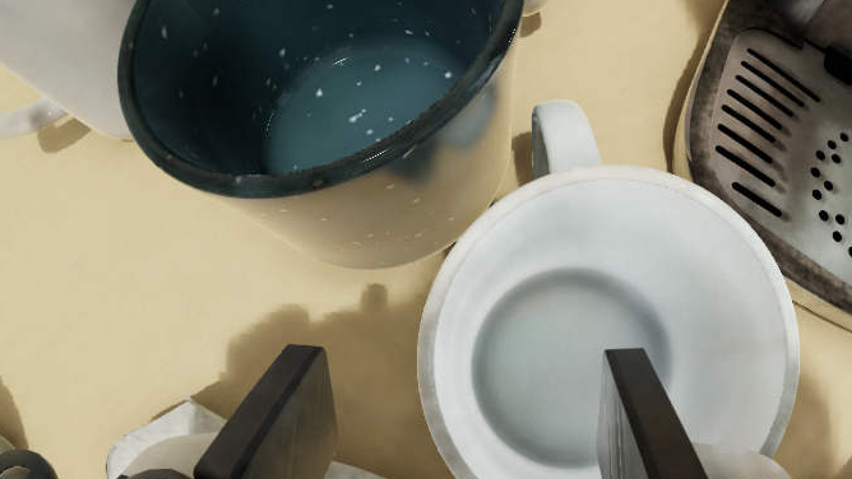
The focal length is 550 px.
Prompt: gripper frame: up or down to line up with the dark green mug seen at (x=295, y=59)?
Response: In gripper coordinates, the vertical direction toward the dark green mug seen at (x=295, y=59) is up.

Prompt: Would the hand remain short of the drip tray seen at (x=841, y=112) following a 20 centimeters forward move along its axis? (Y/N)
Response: N

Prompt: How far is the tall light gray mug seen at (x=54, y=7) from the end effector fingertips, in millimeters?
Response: The fingertips are 161 millimeters from the tall light gray mug seen at (x=54, y=7).

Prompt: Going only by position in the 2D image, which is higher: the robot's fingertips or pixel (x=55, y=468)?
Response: In the 2D image, the robot's fingertips appear higher than pixel (x=55, y=468).

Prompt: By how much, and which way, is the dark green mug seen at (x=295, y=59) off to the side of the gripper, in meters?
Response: From here, 0.074 meters to the left.

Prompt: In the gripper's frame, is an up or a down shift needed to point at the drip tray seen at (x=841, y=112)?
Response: In the tool frame, the vertical direction toward the drip tray seen at (x=841, y=112) is up.

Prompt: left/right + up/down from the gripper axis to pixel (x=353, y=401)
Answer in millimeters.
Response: Aligning the claw with pixel (x=353, y=401) in the gripper's own frame takes 45 millimeters to the left and 48 millimeters down.

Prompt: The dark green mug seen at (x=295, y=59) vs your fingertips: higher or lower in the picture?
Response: The dark green mug seen at (x=295, y=59) is higher in the picture.

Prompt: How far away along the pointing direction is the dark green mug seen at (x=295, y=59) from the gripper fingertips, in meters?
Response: Roughly 0.118 meters ahead of the tips.

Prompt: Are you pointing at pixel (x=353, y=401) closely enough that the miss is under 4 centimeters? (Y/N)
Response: N

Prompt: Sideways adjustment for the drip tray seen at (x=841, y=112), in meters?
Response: Something like 0.140 meters to the right.

